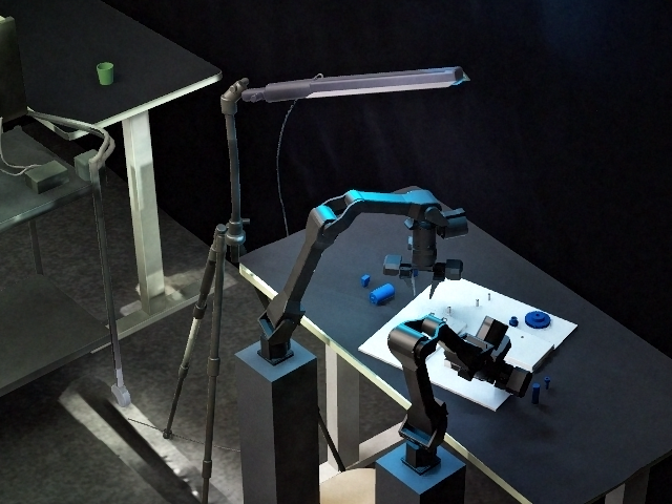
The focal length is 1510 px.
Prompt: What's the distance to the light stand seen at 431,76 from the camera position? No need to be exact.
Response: 336 cm

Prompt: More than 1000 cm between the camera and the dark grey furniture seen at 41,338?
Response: No

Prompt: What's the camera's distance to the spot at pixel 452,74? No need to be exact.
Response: 333 cm

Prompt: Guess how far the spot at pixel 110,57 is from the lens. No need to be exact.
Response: 483 cm

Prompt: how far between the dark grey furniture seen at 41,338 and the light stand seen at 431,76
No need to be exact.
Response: 177 cm

